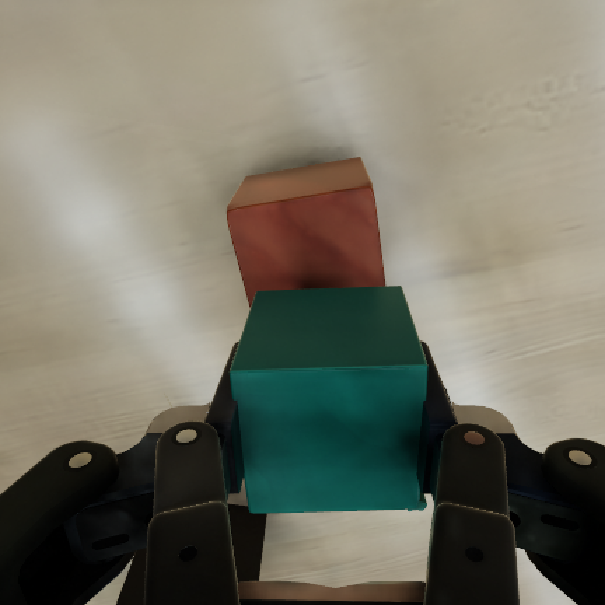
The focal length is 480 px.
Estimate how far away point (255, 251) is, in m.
0.165
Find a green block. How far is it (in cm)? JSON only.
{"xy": [363, 377], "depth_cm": 10.7}
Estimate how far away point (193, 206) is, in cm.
21.0
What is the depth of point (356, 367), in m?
0.106
